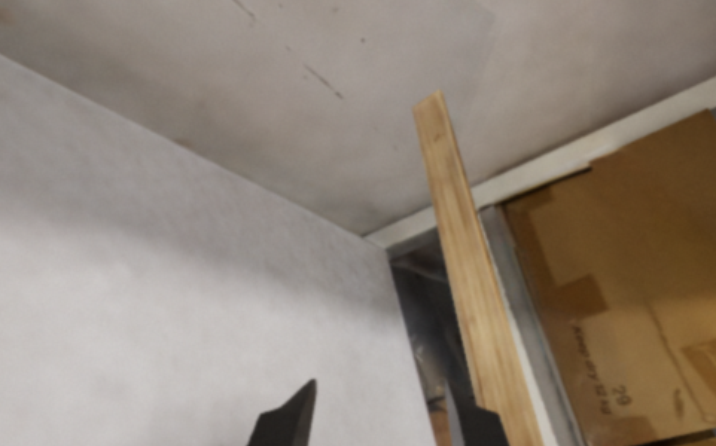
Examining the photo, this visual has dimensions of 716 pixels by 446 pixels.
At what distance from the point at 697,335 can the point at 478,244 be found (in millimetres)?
464

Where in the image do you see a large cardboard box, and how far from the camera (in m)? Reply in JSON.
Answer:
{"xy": [669, 320], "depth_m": 0.650}

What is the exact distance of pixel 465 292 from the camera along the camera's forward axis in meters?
0.344

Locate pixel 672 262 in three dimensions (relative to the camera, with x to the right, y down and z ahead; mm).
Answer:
(429, 54, 667)

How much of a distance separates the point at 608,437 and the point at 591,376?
8.0 centimetres

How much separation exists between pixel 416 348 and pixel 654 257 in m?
0.428

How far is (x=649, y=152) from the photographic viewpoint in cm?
72.4

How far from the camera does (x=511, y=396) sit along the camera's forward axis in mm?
288

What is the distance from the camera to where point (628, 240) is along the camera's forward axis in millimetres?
706

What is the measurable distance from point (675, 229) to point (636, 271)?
0.076m

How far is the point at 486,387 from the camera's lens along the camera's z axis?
0.986ft

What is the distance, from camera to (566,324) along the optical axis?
72.0 centimetres

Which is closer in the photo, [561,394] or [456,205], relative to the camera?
[456,205]

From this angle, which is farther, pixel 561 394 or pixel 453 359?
pixel 453 359

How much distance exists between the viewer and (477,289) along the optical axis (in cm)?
33.9

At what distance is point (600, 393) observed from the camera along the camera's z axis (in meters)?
0.670

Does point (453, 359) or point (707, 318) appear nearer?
point (707, 318)

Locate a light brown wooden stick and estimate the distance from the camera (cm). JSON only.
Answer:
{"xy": [459, 250], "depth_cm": 36.5}

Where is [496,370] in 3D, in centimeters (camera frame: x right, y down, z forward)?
(8.5, 9.0, 30.1)
